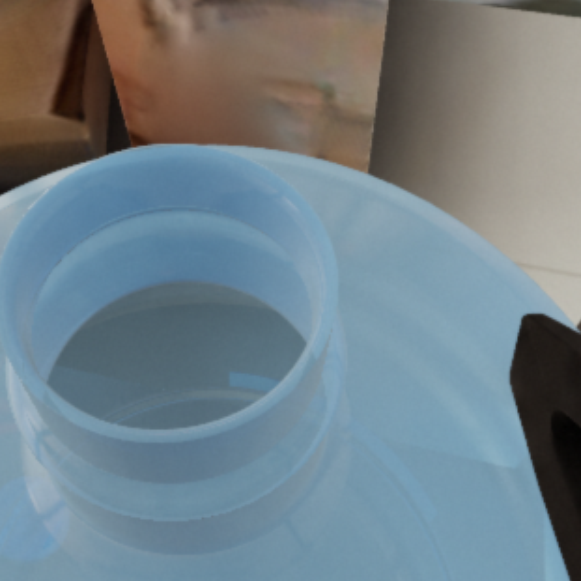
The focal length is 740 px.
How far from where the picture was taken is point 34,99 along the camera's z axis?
2.331 ft

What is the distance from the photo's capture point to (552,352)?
11.1cm

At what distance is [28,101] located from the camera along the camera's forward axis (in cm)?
70.9

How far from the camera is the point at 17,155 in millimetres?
741

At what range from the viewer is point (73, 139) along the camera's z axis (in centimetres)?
74.0

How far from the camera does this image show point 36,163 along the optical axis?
75.7cm
